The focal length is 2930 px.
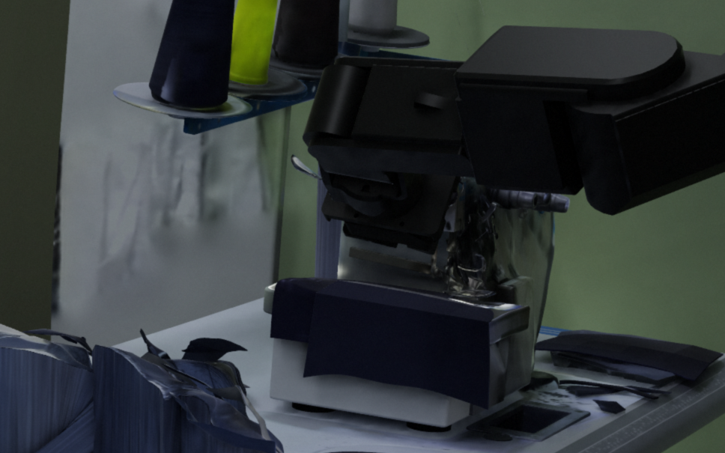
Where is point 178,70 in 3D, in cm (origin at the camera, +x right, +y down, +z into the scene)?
(-17.1, -14.5, 271.9)

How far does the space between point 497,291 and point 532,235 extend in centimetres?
13.0

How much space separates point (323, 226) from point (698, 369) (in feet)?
1.341

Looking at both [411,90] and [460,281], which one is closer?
[411,90]

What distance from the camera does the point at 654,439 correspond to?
2.712 meters

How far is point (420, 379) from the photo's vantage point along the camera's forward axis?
2540 mm

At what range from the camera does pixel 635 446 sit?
266.4cm

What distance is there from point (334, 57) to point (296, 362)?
19.00 inches

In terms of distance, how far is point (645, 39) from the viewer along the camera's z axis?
6.913 feet

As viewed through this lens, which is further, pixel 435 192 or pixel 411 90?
pixel 435 192

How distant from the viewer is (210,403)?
87.82 inches

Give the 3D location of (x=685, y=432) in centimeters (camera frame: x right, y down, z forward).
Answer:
(31.0, 19.7, 280.6)

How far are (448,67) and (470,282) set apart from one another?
44.9 cm

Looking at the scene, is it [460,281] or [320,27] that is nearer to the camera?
[460,281]

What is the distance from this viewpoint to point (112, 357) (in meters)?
2.306

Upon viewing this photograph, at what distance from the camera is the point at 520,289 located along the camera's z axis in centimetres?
268.7

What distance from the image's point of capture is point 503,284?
8.773 feet
